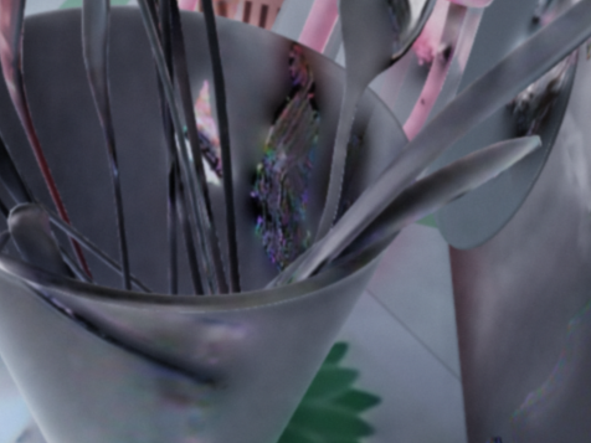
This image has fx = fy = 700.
> Which sits further from the lens, the long knife at <576, 26> or the spot at <383, 51>? Reply in plain English.
The spot at <383, 51> is further away.
> How far away does the spot at <452, 166> sit from the point where this was shot? No need to be exact. Reply in plain English.
About 0.15 m.
> Find the real distance, not the image one, between the long knife at <576, 26> and the spot at <370, 56>. No need to be exact. Reply in plain English.
That's roughly 0.08 m.
> Work out how far the spot at <415, 145> is from the camera's viewpoint. No need to be exact. Reply in plain English.
Approximately 0.15 m.
> Camera distance of the spot at <370, 56>? No need to be exact. Reply in plain English.
Close to 0.19 m.
